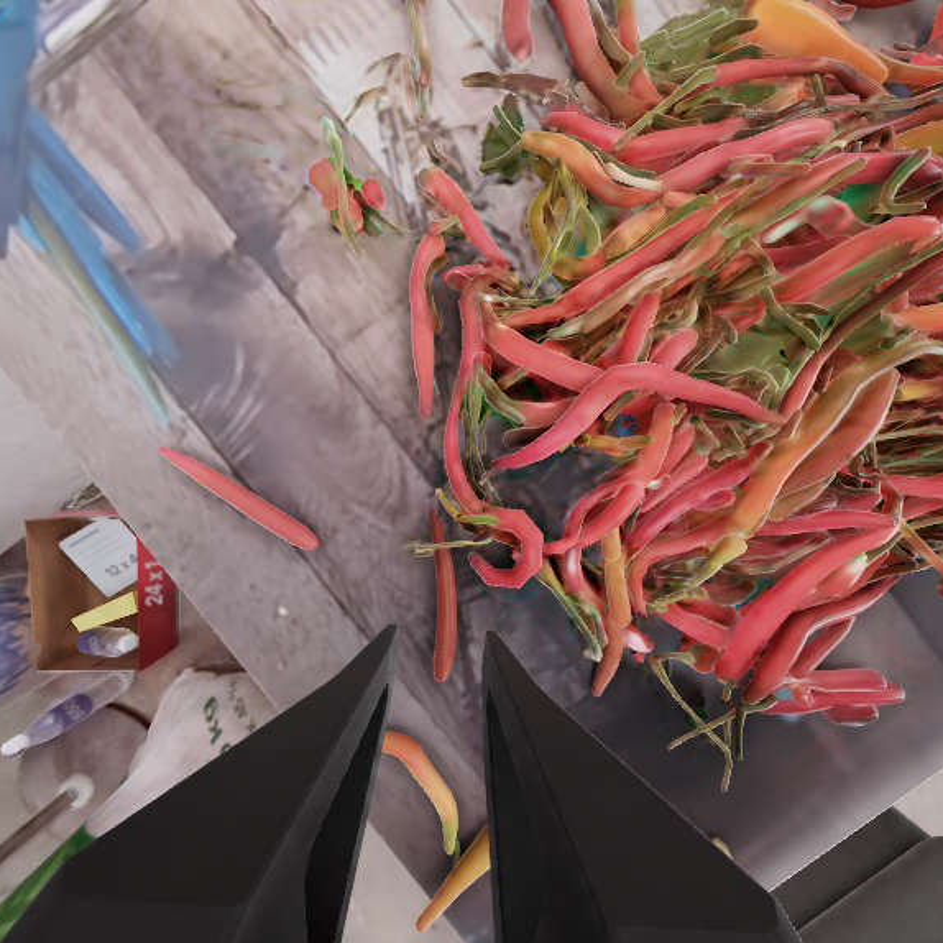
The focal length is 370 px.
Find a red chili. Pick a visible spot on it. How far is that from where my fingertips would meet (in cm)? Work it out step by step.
Where the fingertips would meet: pixel (441, 647), depth ≈ 10.9 cm
Red chili: pixel (444, 579), depth ≈ 14.4 cm
Ahead = object depth − fingertip depth = 14.4 − 10.9 = 3.5 cm
Right of the fingertips ≈ -0.1 cm
Down from the fingertips ≈ -0.9 cm
Distance = √(ahead² + right² + down²) = √(3.5² + (-0.1)² + (-0.9)²) = 3.6 cm
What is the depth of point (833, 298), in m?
0.116
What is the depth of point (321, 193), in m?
0.142
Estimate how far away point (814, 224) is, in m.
0.118
